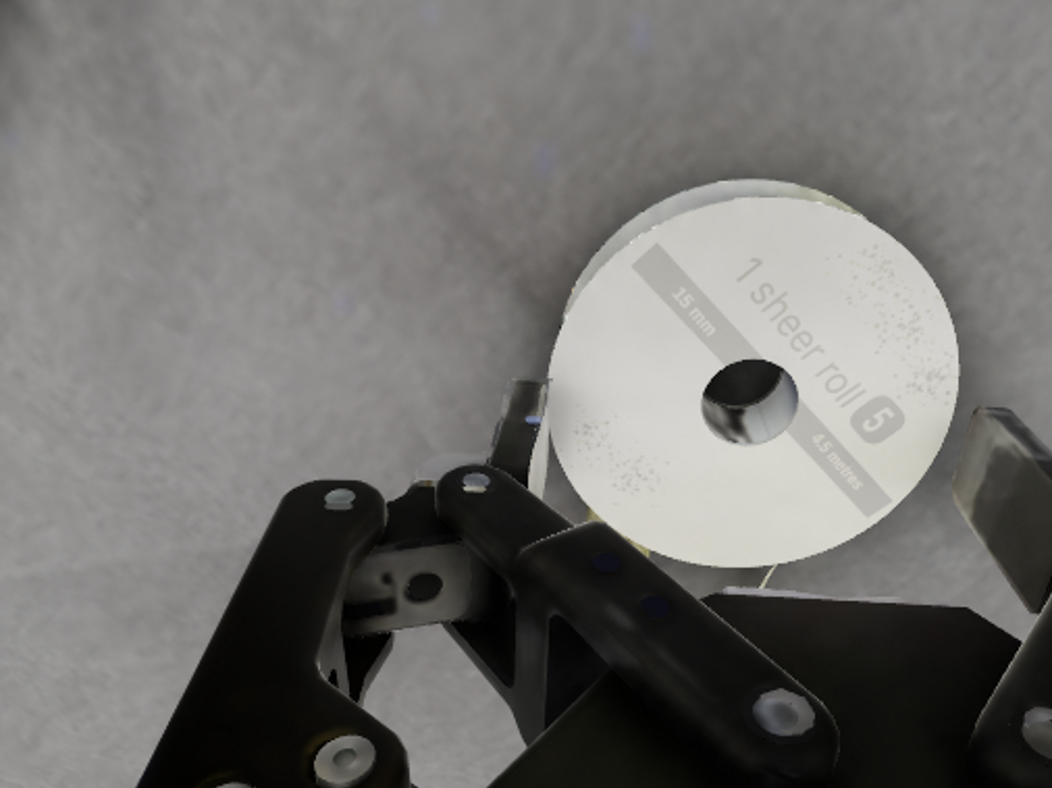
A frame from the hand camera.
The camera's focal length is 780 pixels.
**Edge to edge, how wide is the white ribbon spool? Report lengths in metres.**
0.08

